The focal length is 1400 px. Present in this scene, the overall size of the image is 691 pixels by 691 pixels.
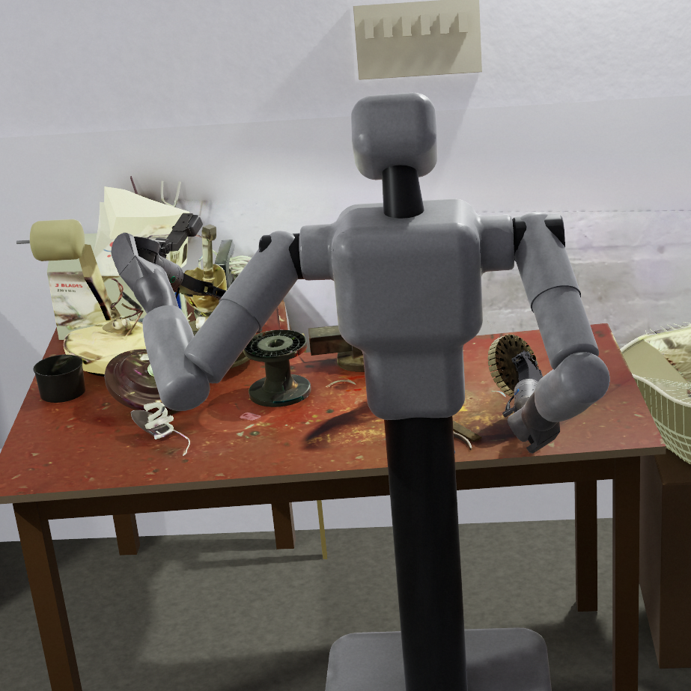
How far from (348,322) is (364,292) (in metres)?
0.067

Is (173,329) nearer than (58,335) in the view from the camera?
Yes

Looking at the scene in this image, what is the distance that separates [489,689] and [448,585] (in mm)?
321

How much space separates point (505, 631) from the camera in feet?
10.152

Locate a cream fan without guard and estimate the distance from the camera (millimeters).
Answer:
(99, 338), 3276 millimeters

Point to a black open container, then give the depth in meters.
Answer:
(57, 374), 3.258 meters

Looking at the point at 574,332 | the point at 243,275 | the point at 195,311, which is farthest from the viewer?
the point at 195,311

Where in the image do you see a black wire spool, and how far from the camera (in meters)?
(267, 348), 3.063 meters

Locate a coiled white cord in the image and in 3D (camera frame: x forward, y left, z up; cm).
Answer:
[153, 428], at (297.1, 40.8, -17.6)

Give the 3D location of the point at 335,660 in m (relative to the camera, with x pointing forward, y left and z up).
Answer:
(3.052, 0.023, -0.688)

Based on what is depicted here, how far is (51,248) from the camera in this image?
3.186m

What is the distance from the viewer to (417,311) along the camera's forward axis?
8.023 feet

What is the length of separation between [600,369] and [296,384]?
981 millimetres

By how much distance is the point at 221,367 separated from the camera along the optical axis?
2418 mm

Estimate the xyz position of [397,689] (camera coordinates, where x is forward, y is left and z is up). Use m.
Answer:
(2.945, -0.109, -0.725)

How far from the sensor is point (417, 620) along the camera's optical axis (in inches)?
109.25

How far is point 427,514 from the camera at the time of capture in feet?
8.738

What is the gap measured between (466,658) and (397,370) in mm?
819

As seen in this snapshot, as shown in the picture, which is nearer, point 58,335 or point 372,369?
point 372,369

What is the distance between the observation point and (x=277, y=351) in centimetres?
305.1

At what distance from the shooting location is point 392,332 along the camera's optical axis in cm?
246.5
